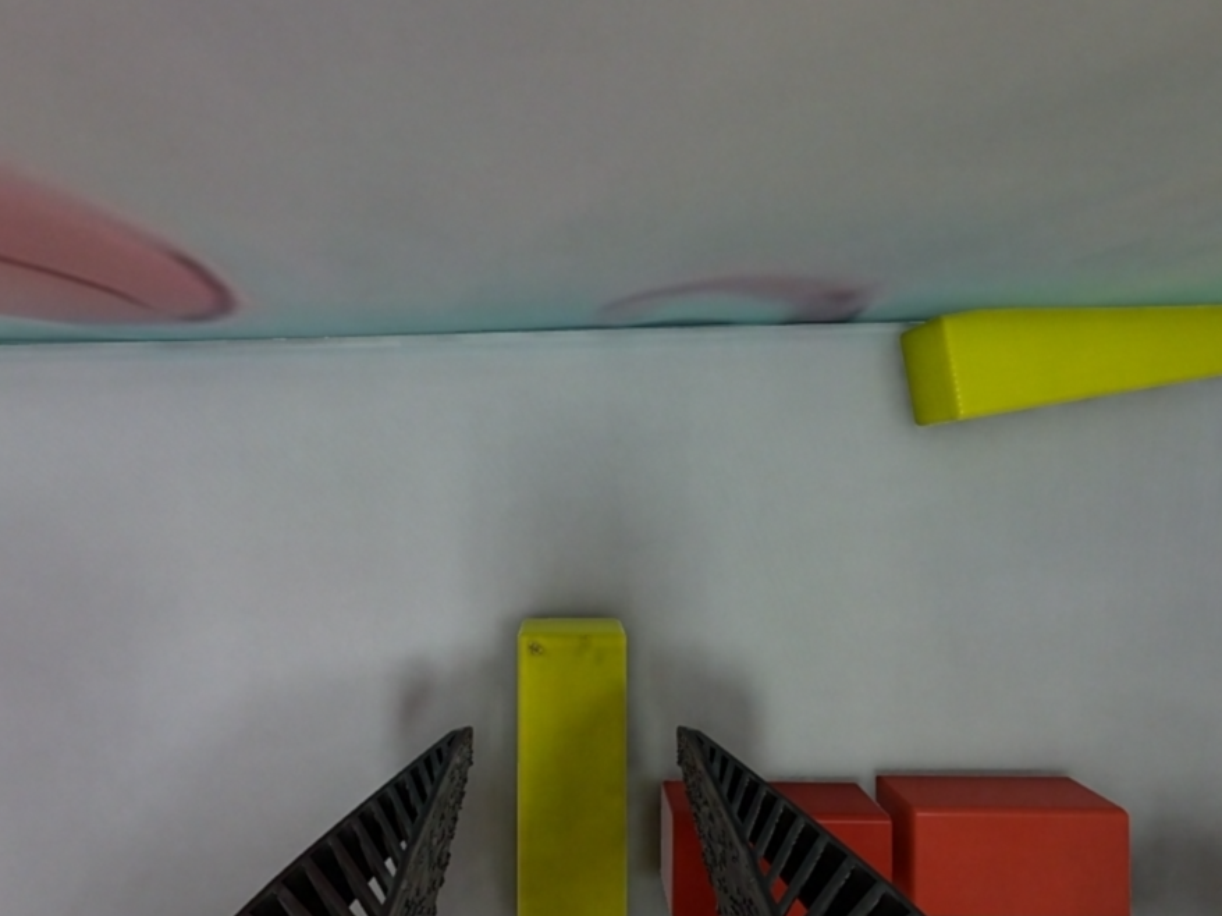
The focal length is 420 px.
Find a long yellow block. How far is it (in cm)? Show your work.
Pixel: (551, 751)
Edges: (518, 794), (626, 794)
Size in the image = 626 - 518 = 108 px
Physical size ~ 3.0 cm
Distance = focal length * physical size / size in the image = 420 * 3.0 / 108 = 11.7 cm
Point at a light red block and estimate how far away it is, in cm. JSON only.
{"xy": [956, 827], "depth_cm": 11.5}
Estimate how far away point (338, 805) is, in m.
0.13
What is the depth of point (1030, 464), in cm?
13.2
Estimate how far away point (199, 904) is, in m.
0.13
